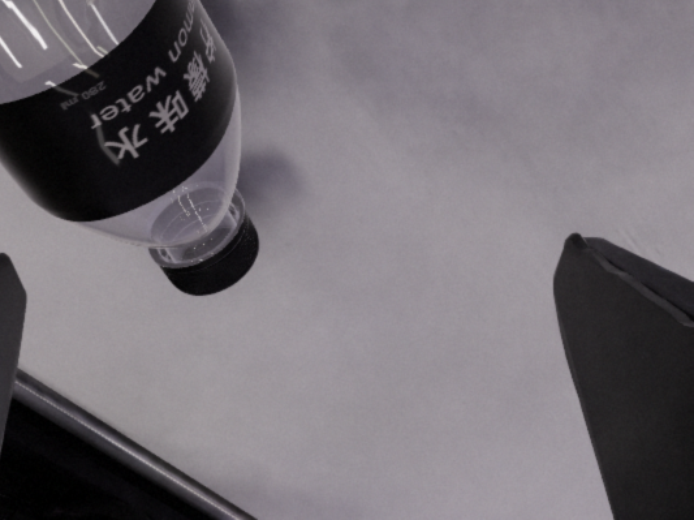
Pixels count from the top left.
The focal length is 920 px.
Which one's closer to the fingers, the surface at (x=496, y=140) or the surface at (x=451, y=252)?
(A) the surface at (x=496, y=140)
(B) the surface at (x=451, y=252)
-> (A) the surface at (x=496, y=140)
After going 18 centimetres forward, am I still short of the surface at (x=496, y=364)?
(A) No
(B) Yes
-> (A) No
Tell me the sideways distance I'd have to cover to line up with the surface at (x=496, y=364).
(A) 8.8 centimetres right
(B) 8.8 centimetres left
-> (A) 8.8 centimetres right
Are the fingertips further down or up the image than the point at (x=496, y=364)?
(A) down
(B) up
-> (B) up
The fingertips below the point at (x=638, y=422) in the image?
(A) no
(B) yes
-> (A) no
